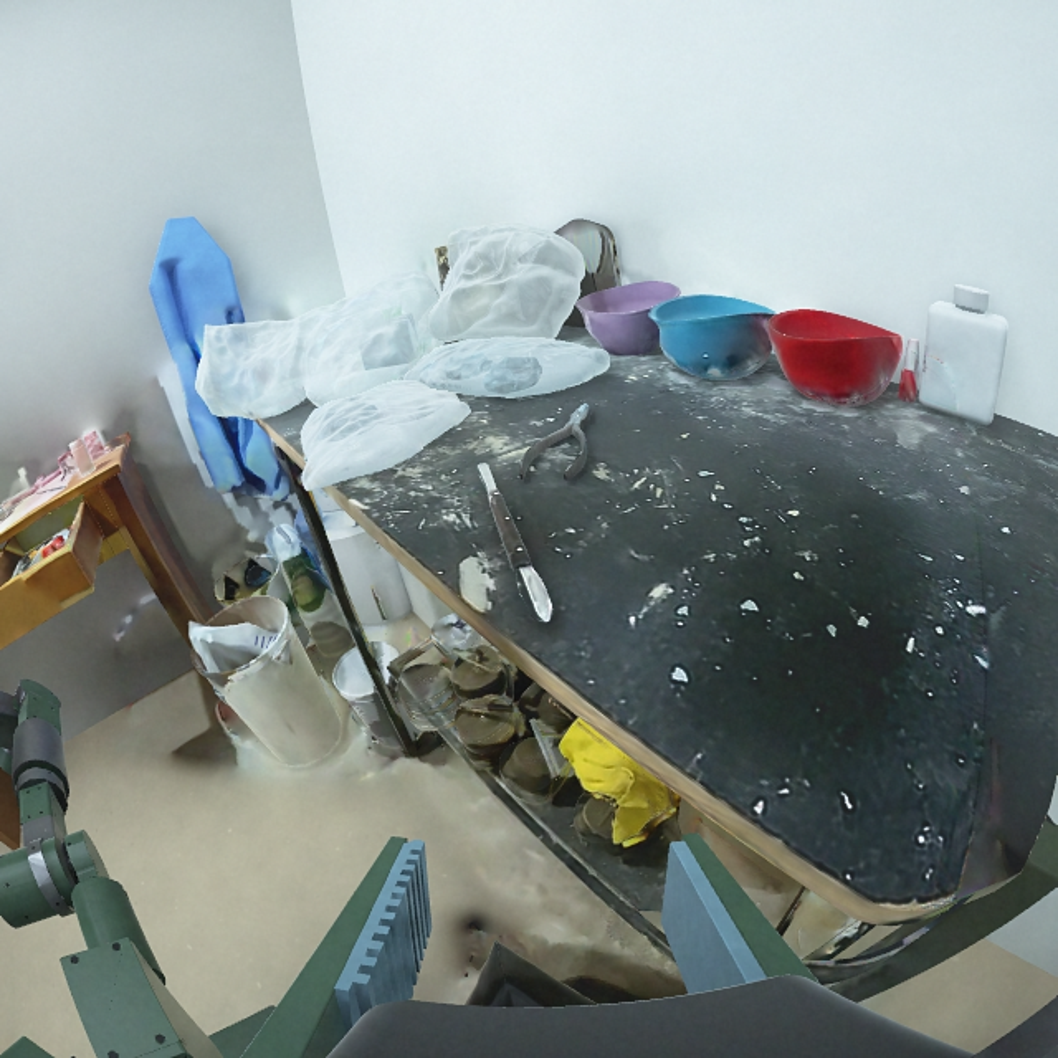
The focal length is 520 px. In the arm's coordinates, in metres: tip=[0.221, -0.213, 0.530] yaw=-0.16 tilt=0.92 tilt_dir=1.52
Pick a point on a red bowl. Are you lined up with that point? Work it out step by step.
Red bowl: at (829, 369)
Spot straight below the gripper: (605, 1014)
Gap right in the image ≈ 0.246 m
Gap up in the image ≈ 0.342 m
Image right, in the arm's axes = (cos(yaw), sin(yaw)) = (cos(-0.16), sin(-0.16)) = (0.987, -0.159)
Image up, in the arm's axes = (-sin(yaw), cos(yaw)) = (0.159, 0.987)
Move = gap right × image right + gap up × image up = 0.246 × (0.987, -0.159) + 0.342 × (0.159, 0.987) = (0.297, 0.298) m
Goal = tip + move = (0.221, -0.213) + (0.297, 0.298) = (0.518, 0.085) m
Length of the move = √(0.297² + 0.298²) = 0.421 m
Lined up (within 0.02 m)? 0.421 ≥ 0.02, so no
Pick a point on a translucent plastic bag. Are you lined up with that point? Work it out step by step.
Translucent plastic bag: at (377, 417)
Spot straight below the gripper: (605, 1014)
Gap right in the image ≈ -0.138 m
Gap up in the image ≈ 0.380 m
Image right, in the arm's axes = (cos(yaw), sin(yaw)) = (cos(-0.16), sin(-0.16)) = (0.987, -0.159)
Image up, in the arm's axes = (-sin(yaw), cos(yaw)) = (0.159, 0.987)
Move = gap right × image right + gap up × image up = -0.138 × (0.987, -0.159) + 0.380 × (0.159, 0.987) = (-0.076, 0.397) m
Goal = tip + move = (0.221, -0.213) + (-0.076, 0.397) = (0.145, 0.184) m
Length of the move = √((-0.076)² + 0.397²) = 0.404 m
Lined up (within 0.02 m)? 0.404 ≥ 0.02, so no
